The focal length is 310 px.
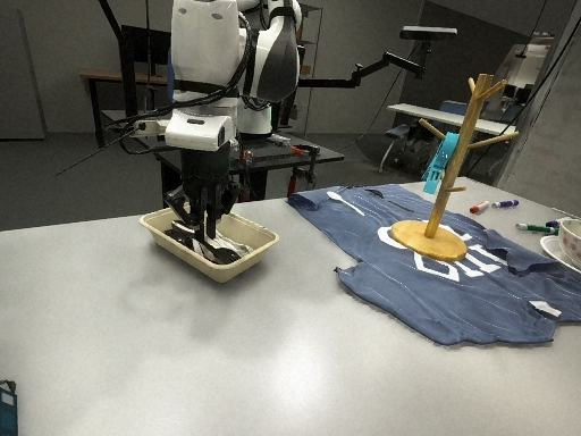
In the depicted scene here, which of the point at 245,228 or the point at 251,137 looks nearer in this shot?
the point at 245,228

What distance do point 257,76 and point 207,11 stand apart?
118 millimetres

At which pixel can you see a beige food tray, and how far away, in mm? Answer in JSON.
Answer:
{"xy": [249, 232], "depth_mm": 590}

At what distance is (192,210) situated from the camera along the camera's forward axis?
0.52 metres

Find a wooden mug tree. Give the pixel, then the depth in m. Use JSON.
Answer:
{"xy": [452, 244], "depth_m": 0.687}

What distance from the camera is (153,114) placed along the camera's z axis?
406 millimetres

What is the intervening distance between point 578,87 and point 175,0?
1.75 m

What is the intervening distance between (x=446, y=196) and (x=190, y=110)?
1.731ft

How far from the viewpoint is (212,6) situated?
14.33 inches

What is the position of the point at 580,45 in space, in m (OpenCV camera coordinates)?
(1.247, -0.740, 1.348)

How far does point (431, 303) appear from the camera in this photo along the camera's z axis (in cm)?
51.4

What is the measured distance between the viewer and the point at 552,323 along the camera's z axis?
1.645 ft

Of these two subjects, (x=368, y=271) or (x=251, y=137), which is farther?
(x=251, y=137)

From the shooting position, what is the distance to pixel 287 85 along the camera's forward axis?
0.48m

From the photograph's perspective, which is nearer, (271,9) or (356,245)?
(271,9)

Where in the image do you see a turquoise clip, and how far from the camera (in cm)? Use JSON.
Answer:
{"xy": [443, 158], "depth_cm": 62.1}

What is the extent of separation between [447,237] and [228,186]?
50.7 centimetres

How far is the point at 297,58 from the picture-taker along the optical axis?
18.94 inches

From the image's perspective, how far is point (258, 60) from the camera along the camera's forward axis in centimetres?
45.8

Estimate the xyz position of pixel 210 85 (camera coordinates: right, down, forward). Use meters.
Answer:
(-0.102, -0.168, 0.399)
